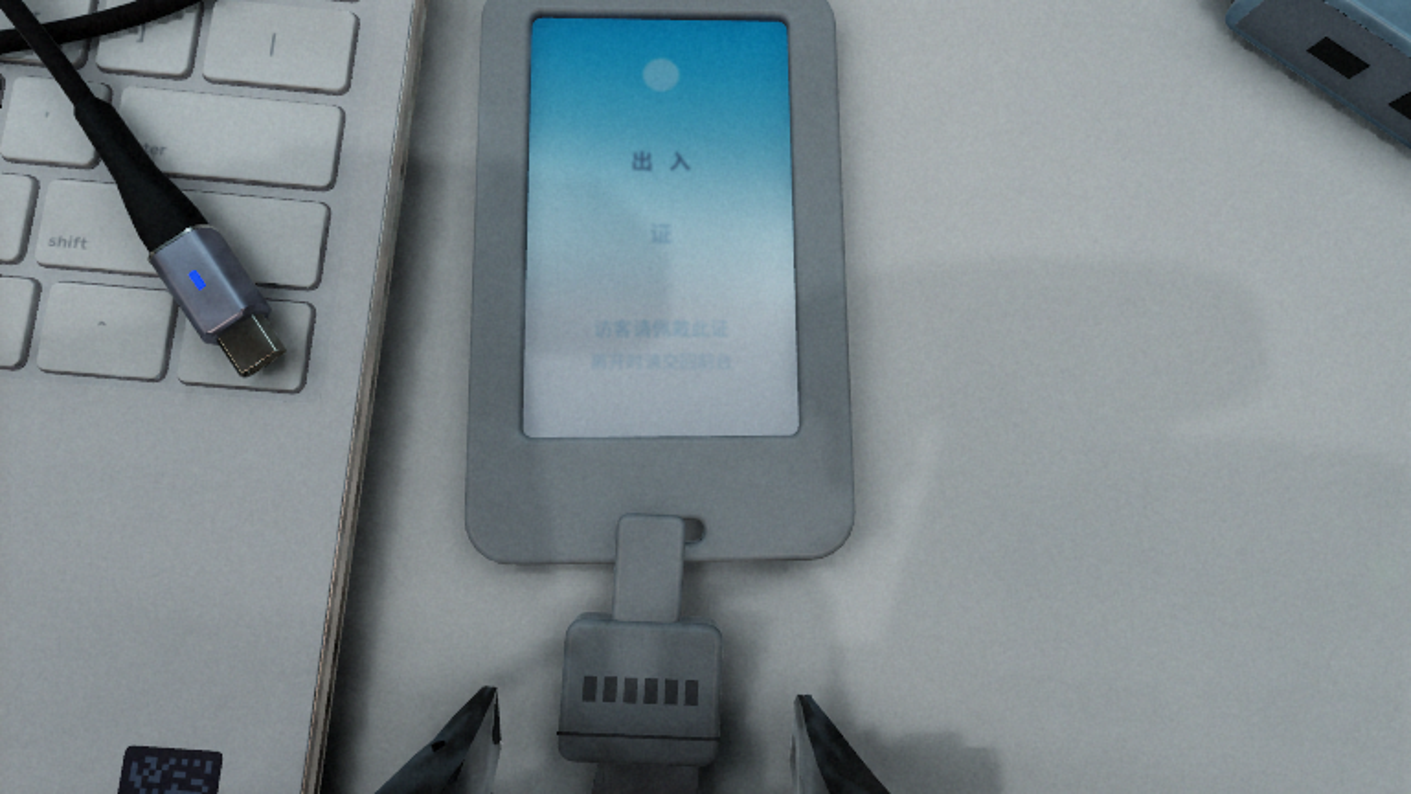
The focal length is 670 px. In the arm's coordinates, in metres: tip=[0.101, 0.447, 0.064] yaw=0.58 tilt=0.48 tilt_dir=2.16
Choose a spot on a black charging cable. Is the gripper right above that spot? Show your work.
Black charging cable: pixel (45, 32)
Spot straight below the gripper: (650, 709)
Gap right in the image ≈ -0.107 m
Gap up in the image ≈ 0.109 m
Image right, in the arm's axes = (cos(yaw), sin(yaw)) = (cos(0.58), sin(0.58)) = (0.836, 0.548)
Image up, in the arm's axes = (-sin(yaw), cos(yaw)) = (-0.548, 0.836)
Move = gap right · image right + gap up · image up = -0.107 · (0.836, 0.548) + 0.109 · (-0.548, 0.836) = (-0.149, 0.032) m
New position = tip + move = (0.101, 0.447) + (-0.149, 0.032) = (-0.048, 0.479) m
Length of the move = √((-0.149)² + 0.032²) = 0.152 m
Lined up (within 0.02 m)? 0.152 ≥ 0.02, so no
